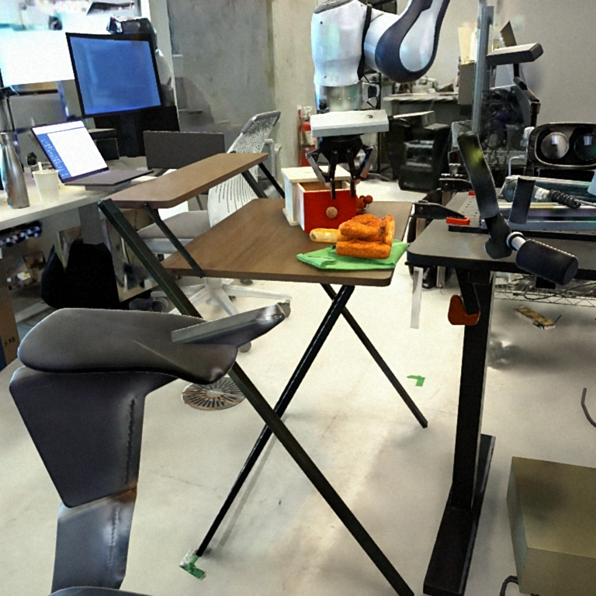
The grey office chair located at x=88, y=397 vs the chunky orange toy located at x=371, y=234: is the first one nearer the camera?
Yes.
Need depth of the green cloth located at x=318, y=258 from the camera. Answer in a sentence.
The z-distance from the camera to the green cloth located at x=318, y=258 is 1084 mm.
Pick the nearer of the rounded electronic equipment located at x=574, y=149 and the surface at x=182, y=530. Answer in a sentence.
In the comparison between the rounded electronic equipment located at x=574, y=149 and the surface at x=182, y=530, the closer to the camera is the rounded electronic equipment located at x=574, y=149.
